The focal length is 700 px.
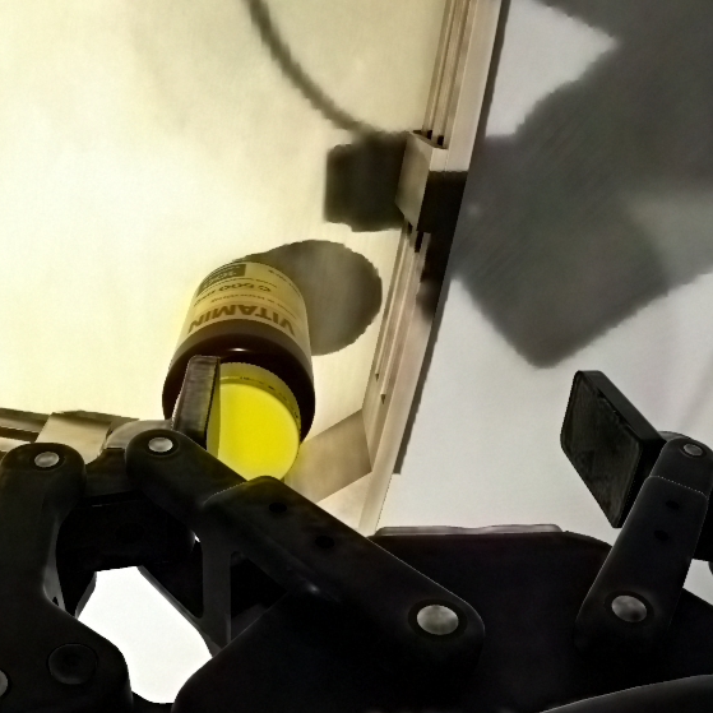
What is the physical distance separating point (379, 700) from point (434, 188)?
19.4cm

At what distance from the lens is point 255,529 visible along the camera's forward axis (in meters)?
0.089

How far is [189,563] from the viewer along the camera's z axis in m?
0.119

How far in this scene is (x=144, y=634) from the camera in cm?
38.2

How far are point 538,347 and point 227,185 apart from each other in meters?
0.164

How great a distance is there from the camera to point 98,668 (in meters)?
0.068

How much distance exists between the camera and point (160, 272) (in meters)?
0.291

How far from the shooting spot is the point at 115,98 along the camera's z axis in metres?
0.258

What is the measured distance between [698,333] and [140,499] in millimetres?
315

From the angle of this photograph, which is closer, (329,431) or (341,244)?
(341,244)

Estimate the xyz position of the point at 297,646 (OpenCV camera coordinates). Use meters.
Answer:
(-0.006, 0.035, 0.079)

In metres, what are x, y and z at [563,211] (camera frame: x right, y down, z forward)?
(0.095, -0.065, 0.303)

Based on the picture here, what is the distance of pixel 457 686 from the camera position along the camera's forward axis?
7.5 centimetres

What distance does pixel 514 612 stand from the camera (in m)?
0.088

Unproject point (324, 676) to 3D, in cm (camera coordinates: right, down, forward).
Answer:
(-0.3, 3.7, 7.5)

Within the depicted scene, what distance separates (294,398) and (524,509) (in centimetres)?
20.4

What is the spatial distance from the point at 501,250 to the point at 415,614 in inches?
9.84

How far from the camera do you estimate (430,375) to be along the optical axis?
0.329 metres

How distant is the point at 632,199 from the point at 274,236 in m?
0.166
